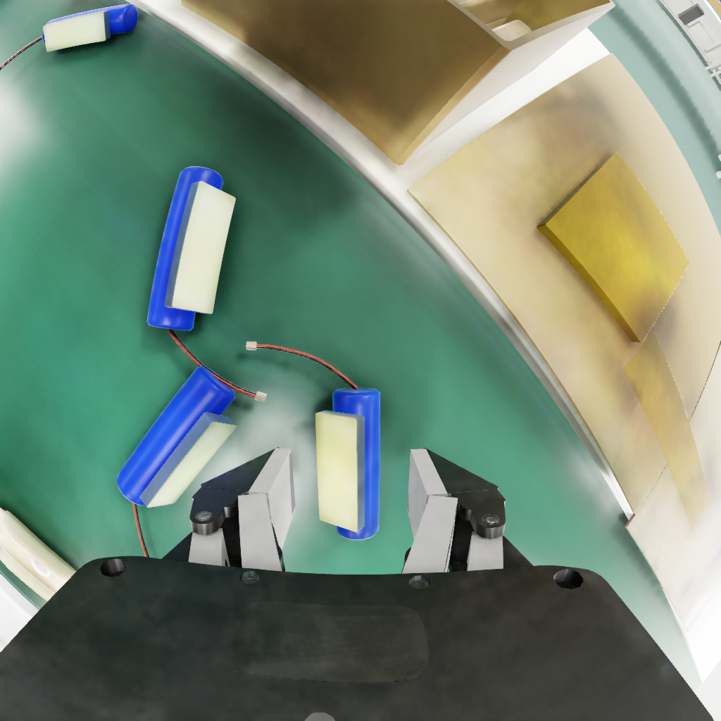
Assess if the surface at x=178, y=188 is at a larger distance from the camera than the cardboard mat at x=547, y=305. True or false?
False
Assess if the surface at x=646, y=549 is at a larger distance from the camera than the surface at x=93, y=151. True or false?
True
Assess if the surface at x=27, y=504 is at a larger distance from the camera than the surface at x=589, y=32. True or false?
False
